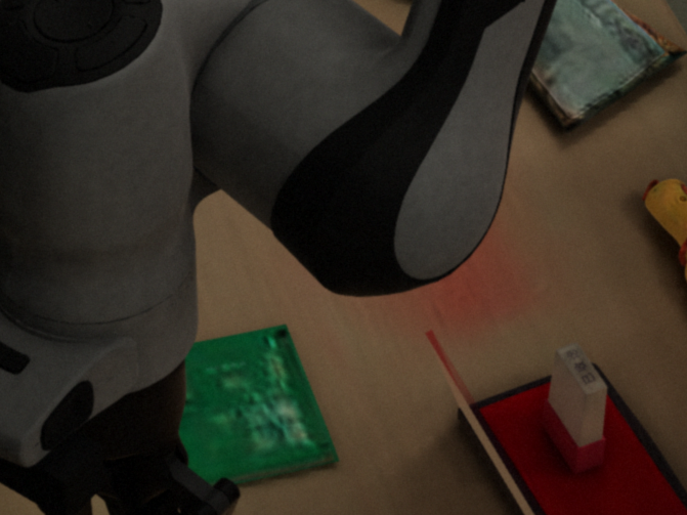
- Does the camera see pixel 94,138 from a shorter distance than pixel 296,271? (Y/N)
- Y
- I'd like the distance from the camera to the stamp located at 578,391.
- 1.48 meters
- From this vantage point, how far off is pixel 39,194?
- 1.13 meters
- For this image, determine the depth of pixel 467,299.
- 1.61 meters
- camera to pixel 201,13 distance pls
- 1.15 meters
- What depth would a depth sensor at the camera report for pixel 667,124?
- 1.70 meters
